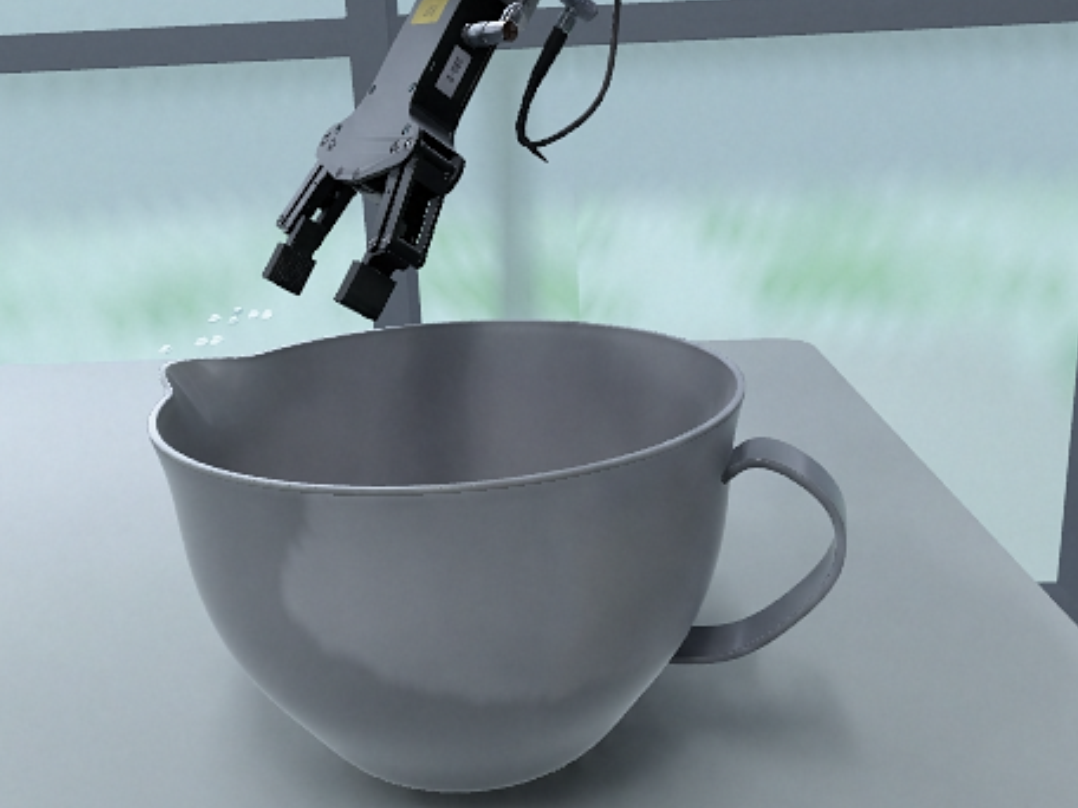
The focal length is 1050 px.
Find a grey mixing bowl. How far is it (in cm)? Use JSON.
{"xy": [530, 464], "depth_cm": 47.7}
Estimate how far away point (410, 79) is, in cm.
43.8
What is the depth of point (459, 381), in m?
0.475
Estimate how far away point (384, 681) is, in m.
0.302
